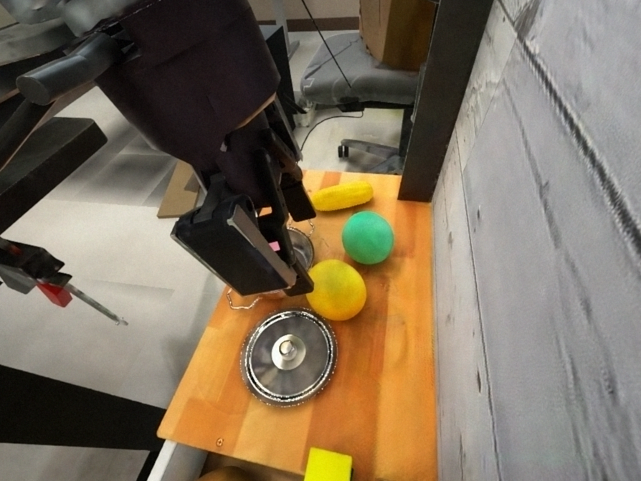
Along the viewing direction, how far away is the silver pot lid seen at <291, 340> (centimeters)? Round it. Answer: Around 30 centimetres.
Check the photo: how much farther is the green ball shaped toy seen at <363, 242> than the yellow cube seen at <333, 467> (centimeters)? Round it. Answer: Around 13 centimetres.
Does the yellow toy corn seen at <336, 201> appear deeper in the image than the yellow ball shaped fruit seen at <331, 277>? Reply YES or NO. Answer: YES.
How far from the surface at <186, 418> is the surface at <41, 220> (centimeters)? Round it. Answer: Around 163 centimetres.
If I'm looking through this camera, how far away is the surface at <418, 150> (centimeters)? Round it. Answer: Around 35 centimetres.
